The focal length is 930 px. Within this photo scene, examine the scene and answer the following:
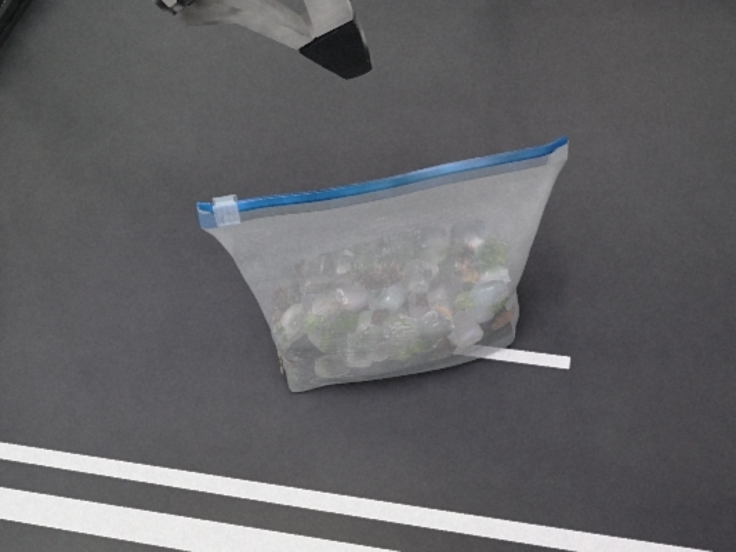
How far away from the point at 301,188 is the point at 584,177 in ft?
0.679

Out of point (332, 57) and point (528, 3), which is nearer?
point (332, 57)

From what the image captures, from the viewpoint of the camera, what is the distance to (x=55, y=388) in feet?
1.943

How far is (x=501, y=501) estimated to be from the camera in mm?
529

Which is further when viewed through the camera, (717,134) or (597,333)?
(717,134)

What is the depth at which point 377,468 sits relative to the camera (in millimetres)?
546

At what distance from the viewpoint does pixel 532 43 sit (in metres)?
0.767

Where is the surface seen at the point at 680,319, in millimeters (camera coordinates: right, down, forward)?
(201, 28, 596)

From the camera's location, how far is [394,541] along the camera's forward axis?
0.519 m

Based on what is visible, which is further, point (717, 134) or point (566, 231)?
point (717, 134)

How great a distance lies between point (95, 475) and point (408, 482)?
0.609 feet

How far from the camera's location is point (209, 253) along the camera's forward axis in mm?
652

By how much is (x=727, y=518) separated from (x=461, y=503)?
5.81 inches

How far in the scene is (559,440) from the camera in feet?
1.804

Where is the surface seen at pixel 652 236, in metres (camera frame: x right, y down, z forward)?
(0.196, -0.027, 0.638)

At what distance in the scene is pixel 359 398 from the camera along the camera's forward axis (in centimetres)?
57.5

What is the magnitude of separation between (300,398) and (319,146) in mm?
218

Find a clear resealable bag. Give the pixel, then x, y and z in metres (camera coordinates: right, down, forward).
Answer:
(350, 278), at (-0.010, 0.001, 0.513)
